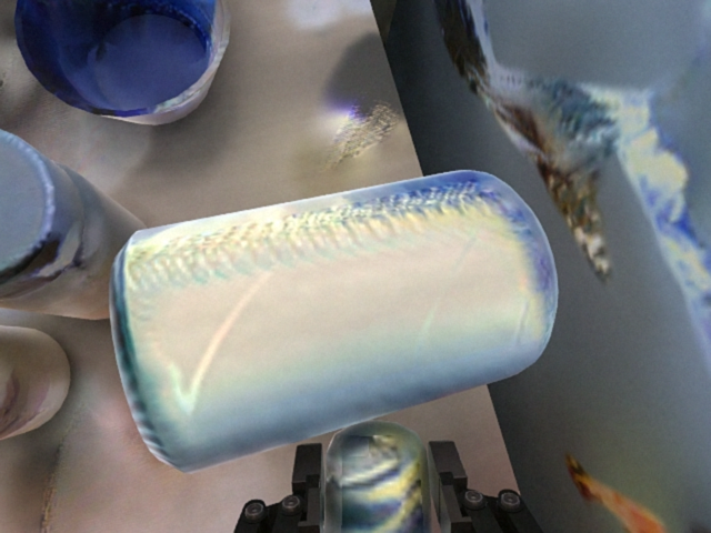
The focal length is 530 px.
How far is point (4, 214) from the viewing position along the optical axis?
0.157 metres

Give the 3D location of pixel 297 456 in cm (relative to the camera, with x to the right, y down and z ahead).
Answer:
(-1.8, 5.9, 16.6)

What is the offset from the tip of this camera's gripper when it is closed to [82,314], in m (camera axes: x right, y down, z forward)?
(-0.123, -0.044, 0.049)

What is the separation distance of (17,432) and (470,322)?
0.200 m

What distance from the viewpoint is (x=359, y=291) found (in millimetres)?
131

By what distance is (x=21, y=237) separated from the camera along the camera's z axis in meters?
0.156

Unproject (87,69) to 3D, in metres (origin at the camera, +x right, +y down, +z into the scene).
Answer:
(-0.133, -0.098, 0.264)

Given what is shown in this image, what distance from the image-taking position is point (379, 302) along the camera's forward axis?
13.2 centimetres

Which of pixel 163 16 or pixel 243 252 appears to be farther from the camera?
pixel 163 16

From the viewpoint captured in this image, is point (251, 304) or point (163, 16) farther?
point (163, 16)

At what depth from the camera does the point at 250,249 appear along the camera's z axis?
0.134 meters

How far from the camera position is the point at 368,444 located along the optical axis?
164mm

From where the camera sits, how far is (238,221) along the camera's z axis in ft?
0.472

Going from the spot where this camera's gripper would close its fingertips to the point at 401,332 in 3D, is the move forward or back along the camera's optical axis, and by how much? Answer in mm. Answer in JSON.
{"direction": "back", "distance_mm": 44}

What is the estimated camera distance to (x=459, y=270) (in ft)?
0.446

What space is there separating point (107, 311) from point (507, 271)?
0.181 meters

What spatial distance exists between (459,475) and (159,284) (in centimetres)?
10.1

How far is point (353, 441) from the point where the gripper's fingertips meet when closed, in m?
0.016

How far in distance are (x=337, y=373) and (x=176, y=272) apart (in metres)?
0.046

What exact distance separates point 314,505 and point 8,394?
0.130 m

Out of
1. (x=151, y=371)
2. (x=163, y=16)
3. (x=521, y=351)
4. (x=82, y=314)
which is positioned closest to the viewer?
(x=151, y=371)

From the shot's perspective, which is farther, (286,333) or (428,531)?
(428,531)

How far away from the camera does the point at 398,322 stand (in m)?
0.133

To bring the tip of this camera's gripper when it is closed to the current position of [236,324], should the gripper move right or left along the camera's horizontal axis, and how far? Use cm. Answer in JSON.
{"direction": "left", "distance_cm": 3.5}

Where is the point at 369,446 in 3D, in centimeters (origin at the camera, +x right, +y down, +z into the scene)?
(0.4, 5.5, 16.4)

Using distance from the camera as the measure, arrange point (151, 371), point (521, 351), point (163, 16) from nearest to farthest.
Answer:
1. point (151, 371)
2. point (521, 351)
3. point (163, 16)
